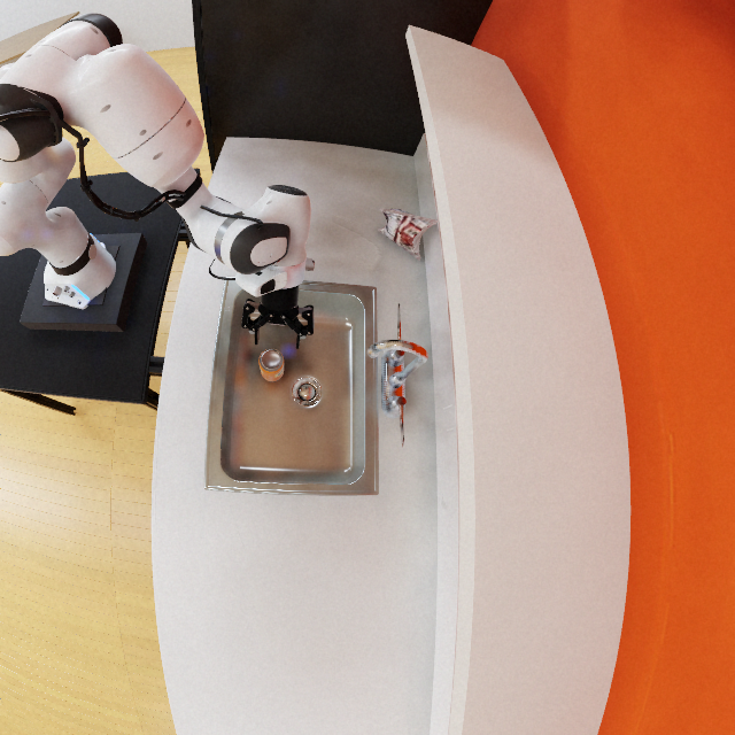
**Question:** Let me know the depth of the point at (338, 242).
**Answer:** The photo places the point at (338, 242) at a depth of 34.4 inches.

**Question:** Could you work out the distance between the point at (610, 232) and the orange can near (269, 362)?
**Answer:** The Euclidean distance from the point at (610, 232) to the orange can near (269, 362) measures 26.7 inches.

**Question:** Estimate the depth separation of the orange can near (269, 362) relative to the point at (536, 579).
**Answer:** Compared with the point at (536, 579), the orange can near (269, 362) is farther from the lens by 20.9 inches.

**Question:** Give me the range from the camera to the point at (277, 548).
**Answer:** The point at (277, 548) appears at a camera distance of 25.8 inches.

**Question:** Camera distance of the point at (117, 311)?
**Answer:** The camera is separated from the point at (117, 311) by 27.8 inches.

